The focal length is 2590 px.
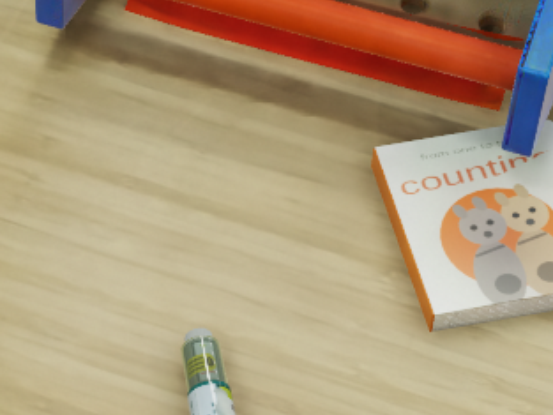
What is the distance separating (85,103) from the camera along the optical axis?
1.246 metres

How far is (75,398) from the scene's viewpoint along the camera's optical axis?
1140 millimetres

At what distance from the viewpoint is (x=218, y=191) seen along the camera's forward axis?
3.993 feet

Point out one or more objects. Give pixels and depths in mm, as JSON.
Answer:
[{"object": "green marker", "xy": [200, 352], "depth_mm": 1136}]

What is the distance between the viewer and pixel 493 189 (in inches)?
47.55

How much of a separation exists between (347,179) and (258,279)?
74 mm

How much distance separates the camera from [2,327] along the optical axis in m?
1.161

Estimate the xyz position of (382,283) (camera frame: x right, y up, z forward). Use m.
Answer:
(0.049, -0.035, 1.189)

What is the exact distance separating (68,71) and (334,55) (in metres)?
0.131

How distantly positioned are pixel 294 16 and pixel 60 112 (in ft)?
0.415

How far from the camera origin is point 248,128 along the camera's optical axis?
1.242m

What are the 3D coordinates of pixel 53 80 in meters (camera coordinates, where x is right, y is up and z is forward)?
(-0.108, 0.062, 1.254)

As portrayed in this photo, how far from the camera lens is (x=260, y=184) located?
4.006ft

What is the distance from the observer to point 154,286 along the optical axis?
118.0cm

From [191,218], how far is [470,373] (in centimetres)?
15.1

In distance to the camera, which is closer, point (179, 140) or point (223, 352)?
point (223, 352)

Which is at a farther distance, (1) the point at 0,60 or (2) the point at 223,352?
(1) the point at 0,60
